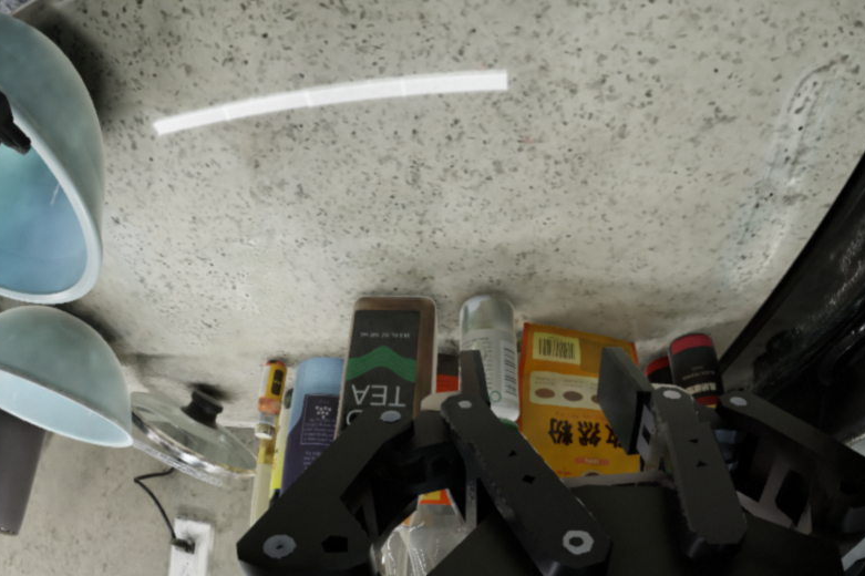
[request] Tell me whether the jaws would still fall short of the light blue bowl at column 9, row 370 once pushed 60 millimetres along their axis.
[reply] yes
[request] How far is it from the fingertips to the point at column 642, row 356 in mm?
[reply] 304 millimetres
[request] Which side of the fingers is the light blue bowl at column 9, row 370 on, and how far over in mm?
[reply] left 398 millimetres
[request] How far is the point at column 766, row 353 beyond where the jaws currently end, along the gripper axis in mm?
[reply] 167 millimetres
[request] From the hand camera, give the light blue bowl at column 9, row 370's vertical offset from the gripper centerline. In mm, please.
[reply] down 55 millimetres
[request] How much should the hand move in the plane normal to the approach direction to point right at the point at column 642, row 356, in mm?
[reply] right 148 millimetres / down 103 millimetres
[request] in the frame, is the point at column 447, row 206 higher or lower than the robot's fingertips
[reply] higher
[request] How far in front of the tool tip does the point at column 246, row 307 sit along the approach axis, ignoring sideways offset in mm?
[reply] 206 millimetres
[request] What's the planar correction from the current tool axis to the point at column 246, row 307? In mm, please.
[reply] left 197 millimetres / down 36 millimetres
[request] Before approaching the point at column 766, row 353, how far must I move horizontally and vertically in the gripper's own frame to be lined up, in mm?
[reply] right 231 millimetres / down 73 millimetres
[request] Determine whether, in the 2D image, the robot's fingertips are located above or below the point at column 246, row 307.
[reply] below
